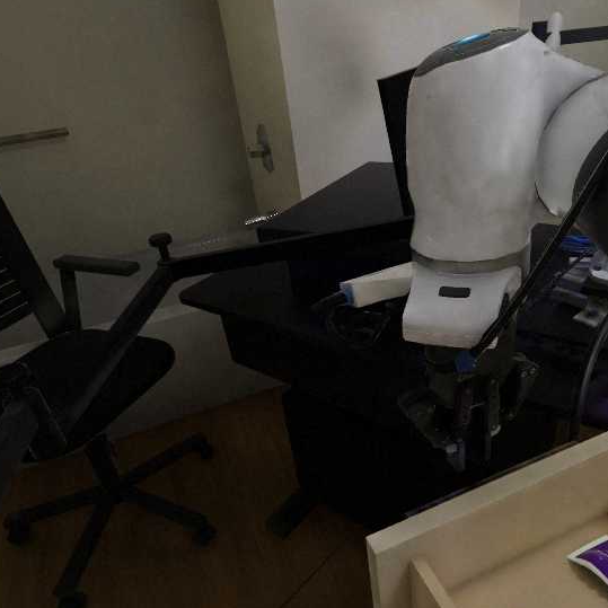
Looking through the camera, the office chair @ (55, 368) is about 1.28m away.
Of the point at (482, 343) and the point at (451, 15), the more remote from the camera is the point at (451, 15).
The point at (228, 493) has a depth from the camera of 1.46m.
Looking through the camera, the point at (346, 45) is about 1.50m away.
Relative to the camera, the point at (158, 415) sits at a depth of 1.78m.
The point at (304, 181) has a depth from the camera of 1.61m.
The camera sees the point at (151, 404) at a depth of 1.75m.
